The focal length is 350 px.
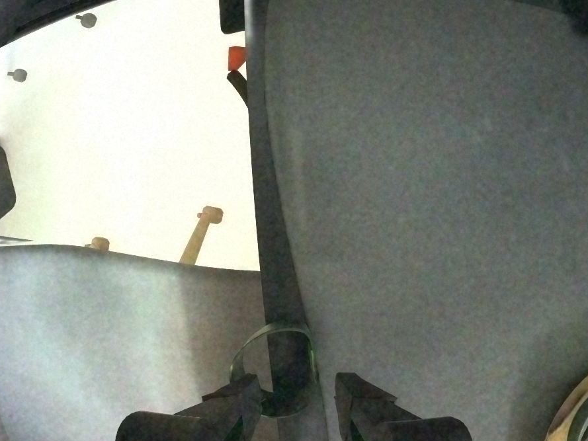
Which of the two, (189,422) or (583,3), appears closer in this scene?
(189,422)

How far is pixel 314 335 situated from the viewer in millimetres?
164

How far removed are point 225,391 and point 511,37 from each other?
23.5 centimetres

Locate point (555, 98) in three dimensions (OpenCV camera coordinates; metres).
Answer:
(0.157, -0.074, 0.159)

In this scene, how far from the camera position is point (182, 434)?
0.069 metres

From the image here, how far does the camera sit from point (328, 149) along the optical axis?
0.164 m

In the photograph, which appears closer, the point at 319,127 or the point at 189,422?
the point at 189,422

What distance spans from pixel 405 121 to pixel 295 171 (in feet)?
0.198

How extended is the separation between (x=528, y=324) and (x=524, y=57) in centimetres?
15.7

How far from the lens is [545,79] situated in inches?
6.26

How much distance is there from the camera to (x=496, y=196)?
0.530 ft

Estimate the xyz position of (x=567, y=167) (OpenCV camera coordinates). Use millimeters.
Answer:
(160, -31, 159)

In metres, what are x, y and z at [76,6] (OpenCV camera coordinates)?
(-0.138, -0.134, 0.161)

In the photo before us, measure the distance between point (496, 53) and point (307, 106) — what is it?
0.116 m

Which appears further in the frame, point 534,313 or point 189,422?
point 534,313

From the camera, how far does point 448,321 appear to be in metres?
0.163

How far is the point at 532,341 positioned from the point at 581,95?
15.7 cm

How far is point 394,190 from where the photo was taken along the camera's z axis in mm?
163

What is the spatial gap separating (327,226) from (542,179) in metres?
0.126

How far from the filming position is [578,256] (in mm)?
160

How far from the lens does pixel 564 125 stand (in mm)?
159
